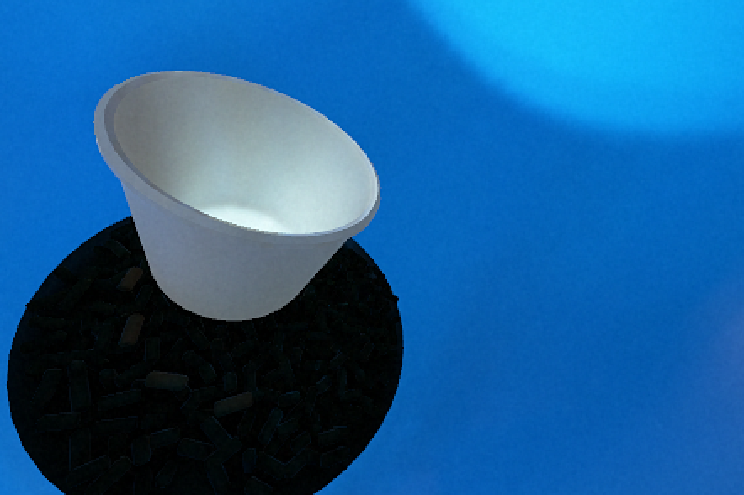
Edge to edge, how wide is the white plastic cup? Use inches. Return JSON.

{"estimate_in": 3}

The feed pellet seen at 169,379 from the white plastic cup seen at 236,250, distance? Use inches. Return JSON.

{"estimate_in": 2}

